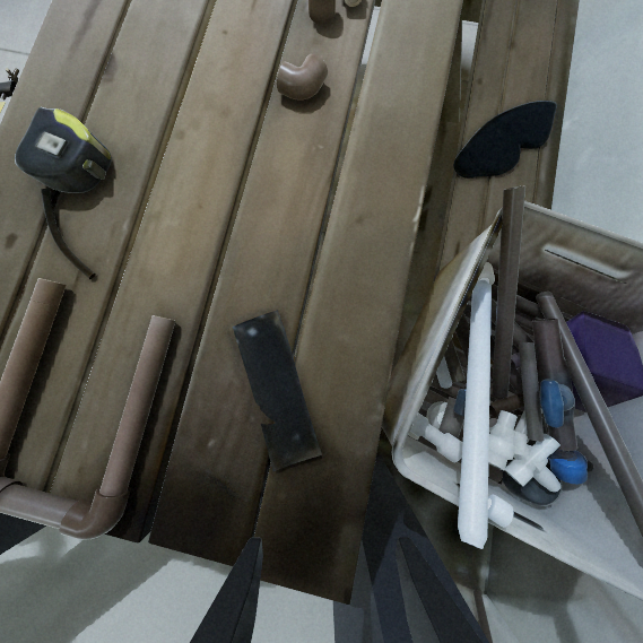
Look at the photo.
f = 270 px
please estimate depth for the white tube at x=489, y=507
Answer: 10.8 inches
How far back from the lens is the point at x=340, y=321?
Answer: 10.7 inches
Compared to the point at x=498, y=354, how much farther from the lens is the point at x=305, y=597?
Answer: 10.0 inches
Compared with the long brown pipe at x=600, y=419, is the point at x=255, y=433 farther from the camera?
Answer: no
What's the camera's distance to the white pipe fitting at x=506, y=449?
Answer: 14.5 inches
Which object has the greater depth, the point at x=319, y=224 or the point at x=432, y=557?
Answer: the point at x=432, y=557
